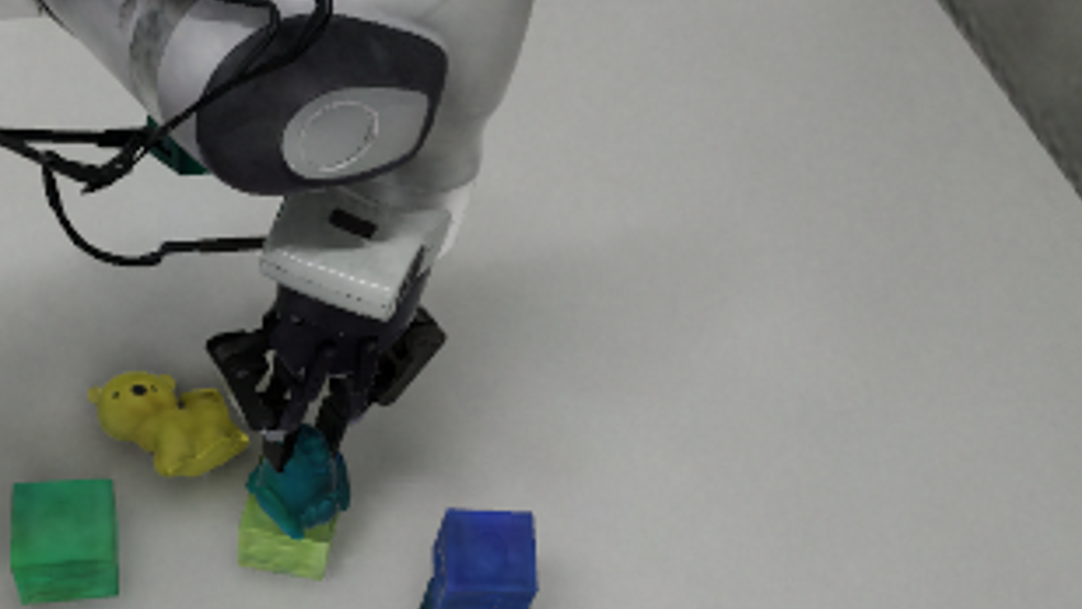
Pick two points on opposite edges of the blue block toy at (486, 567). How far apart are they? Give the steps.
Physical size ~ 6.2 cm
Endpoints: (434, 567), (535, 567)
Size in pixels = 535 - 434 = 101 px
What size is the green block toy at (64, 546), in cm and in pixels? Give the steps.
Physical size ~ 7.4 cm
Endpoints: (64, 479), (64, 602)
Size in pixels = 602 - 479 = 123 px
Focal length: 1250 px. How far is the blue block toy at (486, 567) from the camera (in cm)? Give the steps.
Depth = focal length * physical size / size in pixels = 1250 * 6.2 / 101 = 76.7 cm
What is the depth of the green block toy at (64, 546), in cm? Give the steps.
Depth = focal length * physical size / size in pixels = 1250 * 7.4 / 123 = 75.2 cm
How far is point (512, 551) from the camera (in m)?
0.754
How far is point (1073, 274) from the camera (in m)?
1.239
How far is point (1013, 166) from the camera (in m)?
1.304
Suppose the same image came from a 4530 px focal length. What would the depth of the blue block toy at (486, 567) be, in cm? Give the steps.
Depth = focal length * physical size / size in pixels = 4530 * 6.2 / 101 = 278.1 cm
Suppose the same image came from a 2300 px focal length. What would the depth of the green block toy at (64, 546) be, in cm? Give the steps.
Depth = focal length * physical size / size in pixels = 2300 * 7.4 / 123 = 138.4 cm
